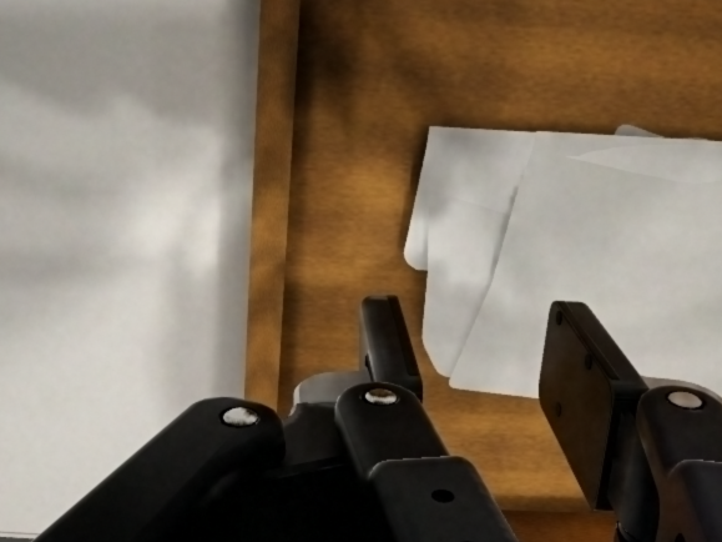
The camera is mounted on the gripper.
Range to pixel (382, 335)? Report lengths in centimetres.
Looks like 15.0 cm.

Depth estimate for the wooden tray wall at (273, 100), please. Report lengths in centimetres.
I'd estimate 19.3 cm.

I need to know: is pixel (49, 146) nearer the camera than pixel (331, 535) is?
no

